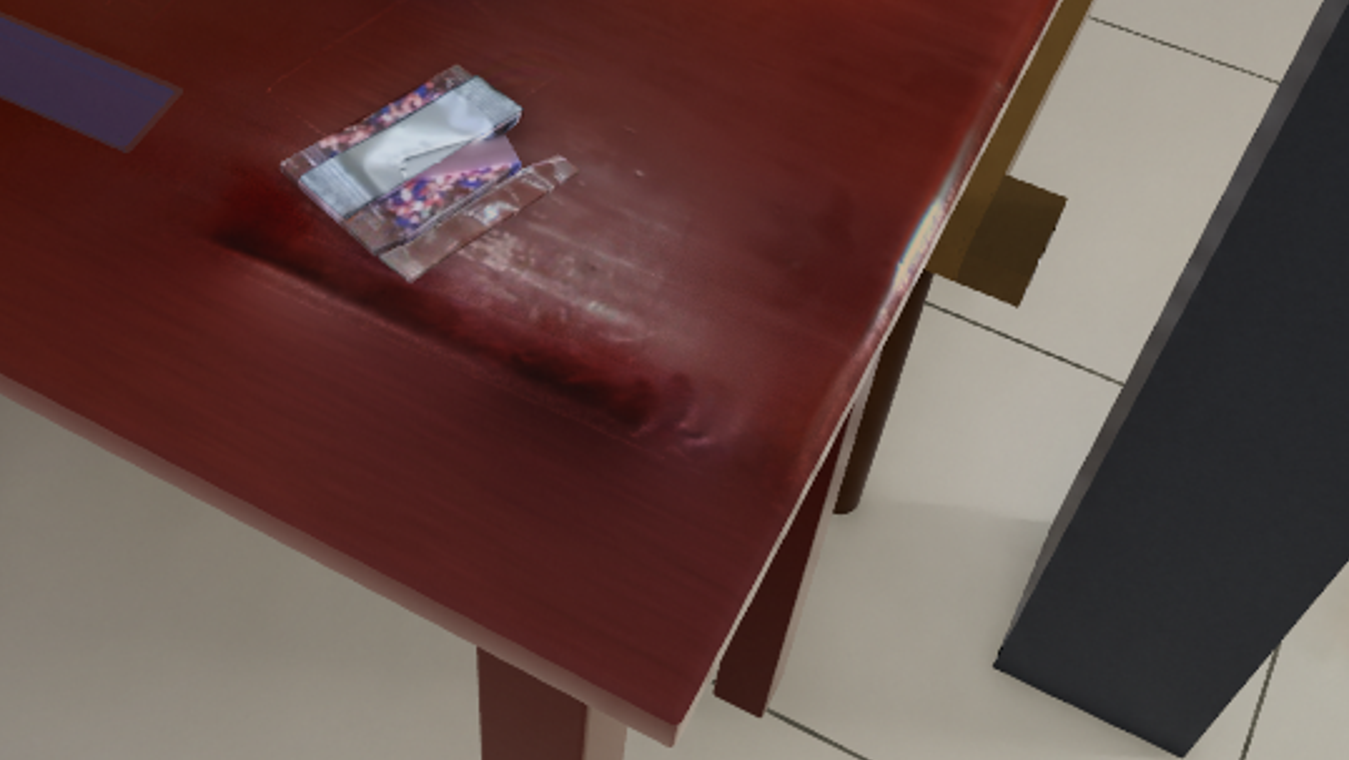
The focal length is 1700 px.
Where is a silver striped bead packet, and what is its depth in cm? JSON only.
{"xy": [349, 171], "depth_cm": 53.5}
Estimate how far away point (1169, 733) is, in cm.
118.7
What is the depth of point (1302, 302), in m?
0.843
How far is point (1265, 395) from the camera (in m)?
0.903
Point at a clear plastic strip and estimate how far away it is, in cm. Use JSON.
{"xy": [492, 216], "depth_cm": 52.7}
